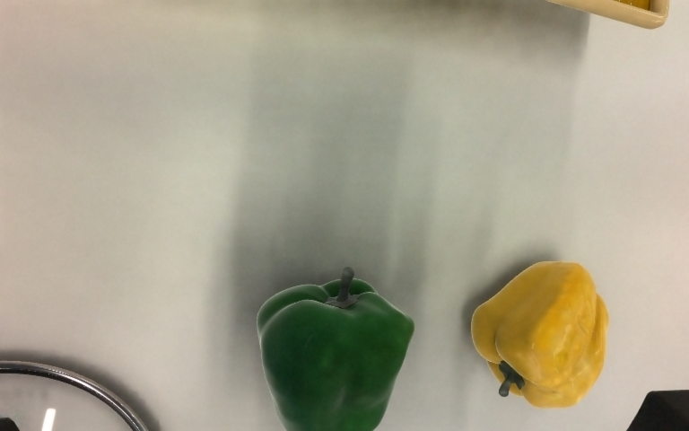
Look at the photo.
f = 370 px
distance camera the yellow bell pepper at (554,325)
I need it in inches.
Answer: 8.0 in
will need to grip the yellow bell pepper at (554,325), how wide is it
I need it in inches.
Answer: 3.2 in
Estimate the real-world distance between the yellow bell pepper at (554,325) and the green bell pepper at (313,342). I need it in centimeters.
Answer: 13.4 cm
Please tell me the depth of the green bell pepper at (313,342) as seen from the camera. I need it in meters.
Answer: 0.163 m
